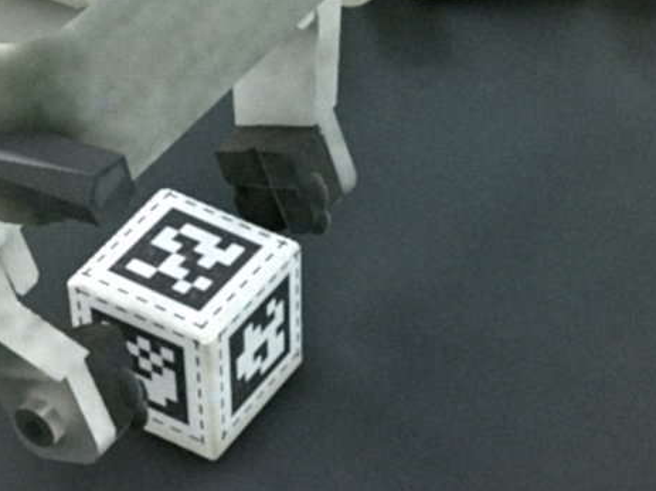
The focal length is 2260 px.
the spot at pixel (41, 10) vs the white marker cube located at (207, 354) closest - the spot at pixel (41, 10)
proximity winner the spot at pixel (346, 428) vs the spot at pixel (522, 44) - the spot at pixel (346, 428)
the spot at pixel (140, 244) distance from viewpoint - 395 millimetres
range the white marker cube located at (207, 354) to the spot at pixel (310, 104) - 51 millimetres
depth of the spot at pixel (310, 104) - 400 millimetres
